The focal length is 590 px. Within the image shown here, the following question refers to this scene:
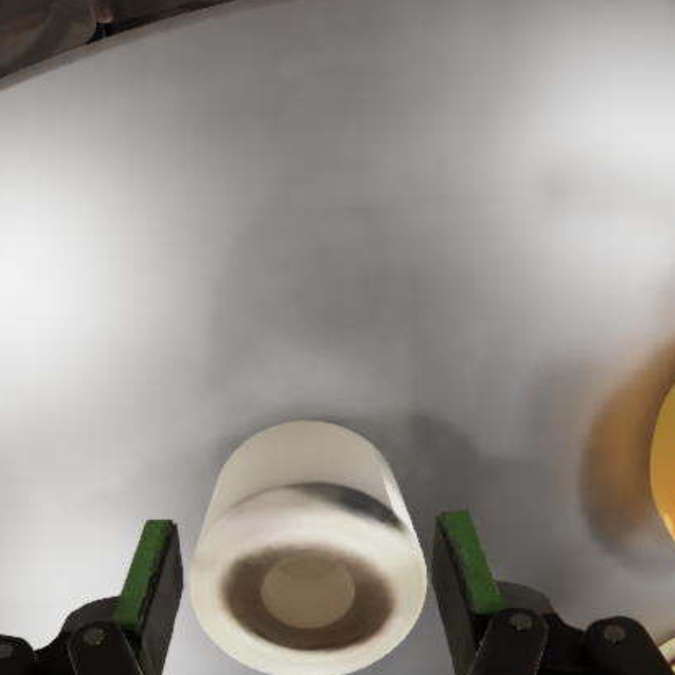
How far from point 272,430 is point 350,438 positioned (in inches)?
0.89

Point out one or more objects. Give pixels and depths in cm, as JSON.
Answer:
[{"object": "white hollow cylinder", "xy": [344, 563], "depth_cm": 12.9}]

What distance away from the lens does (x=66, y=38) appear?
0.199m

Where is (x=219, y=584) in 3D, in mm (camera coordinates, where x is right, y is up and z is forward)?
(-27, -58, 128)

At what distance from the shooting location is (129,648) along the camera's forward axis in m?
0.096

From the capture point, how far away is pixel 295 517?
126mm

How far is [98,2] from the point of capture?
0.203 metres

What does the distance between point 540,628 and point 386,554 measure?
0.135 feet

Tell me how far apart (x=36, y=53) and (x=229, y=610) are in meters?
0.218

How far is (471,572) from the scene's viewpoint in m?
0.119

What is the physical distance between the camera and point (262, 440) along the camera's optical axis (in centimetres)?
16.1

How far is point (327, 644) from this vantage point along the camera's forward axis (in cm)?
13.3

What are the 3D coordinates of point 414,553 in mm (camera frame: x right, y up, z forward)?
(18, -49, 129)

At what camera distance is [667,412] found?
16.7 cm
